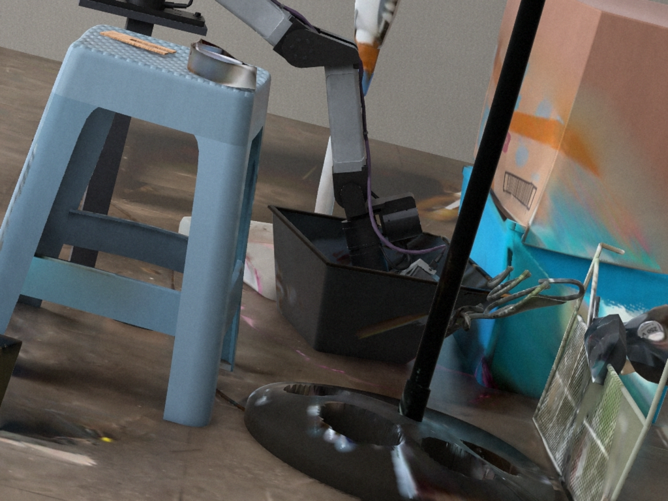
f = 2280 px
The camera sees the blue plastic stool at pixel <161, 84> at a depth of 319cm.
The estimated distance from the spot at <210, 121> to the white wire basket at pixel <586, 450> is 75cm.
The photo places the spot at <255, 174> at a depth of 344cm.
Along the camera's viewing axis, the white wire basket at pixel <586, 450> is 339cm out.
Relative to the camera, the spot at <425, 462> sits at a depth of 316cm.
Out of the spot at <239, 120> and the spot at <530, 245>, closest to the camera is the spot at <239, 120>.
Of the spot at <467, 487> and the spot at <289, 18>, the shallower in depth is the spot at <467, 487>.
